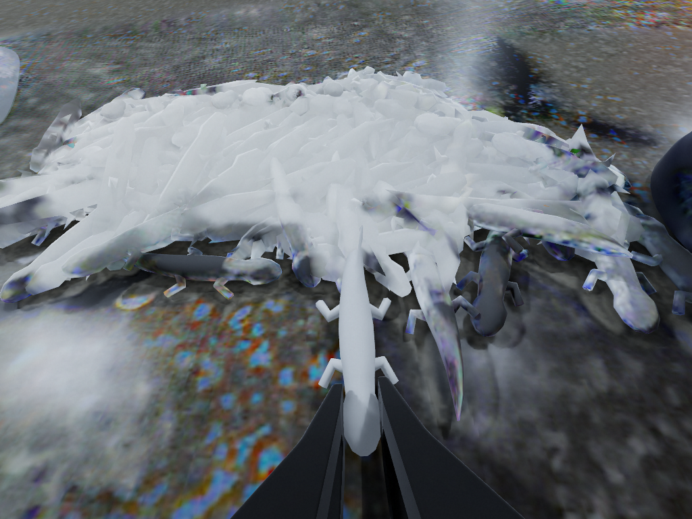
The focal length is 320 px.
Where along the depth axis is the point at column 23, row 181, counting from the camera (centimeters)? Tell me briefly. Close to 18.5 cm.
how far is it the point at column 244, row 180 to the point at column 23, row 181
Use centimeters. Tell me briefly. Approximately 13.5 cm.
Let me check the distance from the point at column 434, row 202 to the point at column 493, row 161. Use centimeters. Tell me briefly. I'd say 4.7 cm.
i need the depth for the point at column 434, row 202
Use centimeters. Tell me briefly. The point at column 434, row 202 sits about 15.5 cm away.
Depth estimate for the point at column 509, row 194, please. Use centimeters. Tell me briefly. Roughly 16.0 cm.
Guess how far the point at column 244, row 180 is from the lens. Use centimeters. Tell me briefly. Close to 16.9 cm.
